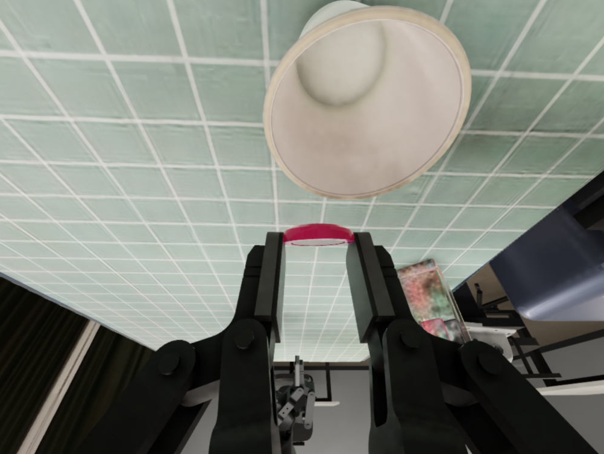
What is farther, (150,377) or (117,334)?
(117,334)

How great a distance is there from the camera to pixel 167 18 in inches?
5.00

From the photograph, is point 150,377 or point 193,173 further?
point 193,173

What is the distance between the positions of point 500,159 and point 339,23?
0.674 ft

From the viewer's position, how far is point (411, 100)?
115 millimetres

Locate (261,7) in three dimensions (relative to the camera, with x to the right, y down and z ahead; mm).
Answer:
(-21, -114, 124)

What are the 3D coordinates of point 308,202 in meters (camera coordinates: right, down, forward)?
(0.007, -0.024, 0.238)

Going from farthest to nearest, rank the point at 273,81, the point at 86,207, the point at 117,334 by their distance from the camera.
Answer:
the point at 117,334
the point at 86,207
the point at 273,81

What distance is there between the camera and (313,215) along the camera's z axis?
25.3cm

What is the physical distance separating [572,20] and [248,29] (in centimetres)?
17.6

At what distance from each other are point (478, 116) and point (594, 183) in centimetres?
17.5

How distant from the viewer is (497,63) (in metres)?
0.145

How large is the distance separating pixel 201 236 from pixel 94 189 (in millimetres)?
107

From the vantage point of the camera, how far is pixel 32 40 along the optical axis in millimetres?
134

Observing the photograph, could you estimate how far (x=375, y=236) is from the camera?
0.929 feet

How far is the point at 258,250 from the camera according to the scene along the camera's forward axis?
94mm

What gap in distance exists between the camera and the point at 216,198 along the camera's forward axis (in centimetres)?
23.2

